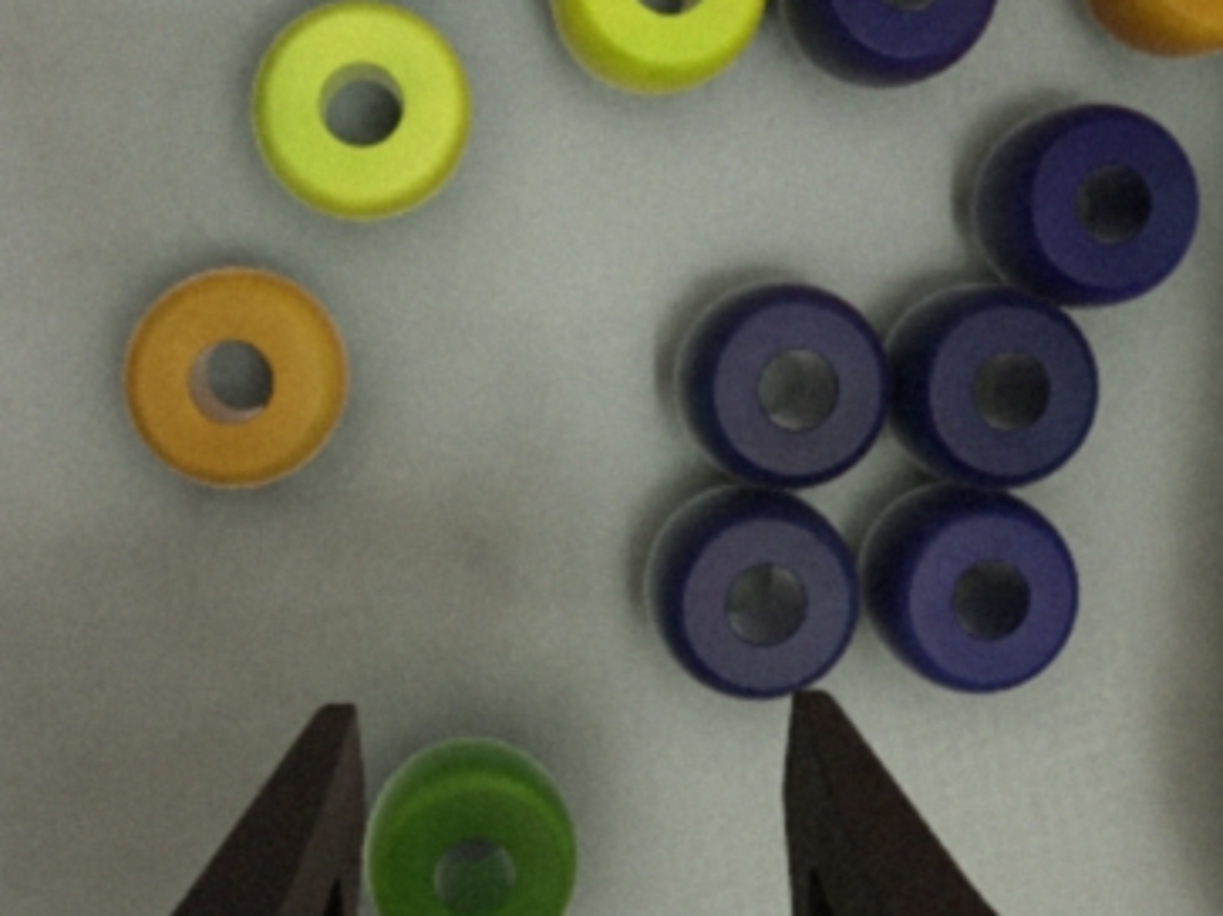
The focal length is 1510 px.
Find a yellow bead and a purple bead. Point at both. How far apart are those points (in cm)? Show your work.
Yellow bead: pixel (372, 55), depth ≈ 19.0 cm
Purple bead: pixel (1029, 624), depth ≈ 20.2 cm
Difference across the image ≈ 11.4 cm
Depth difference = 20.2 − 19.0 = 1.2 cm
Total distance = √(difference across the image² + depth difference²) = √(11.4² + 1.2²) = 11.5 cm
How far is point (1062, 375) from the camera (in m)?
0.201
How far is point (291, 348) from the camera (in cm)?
19.0
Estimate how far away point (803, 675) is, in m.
0.198
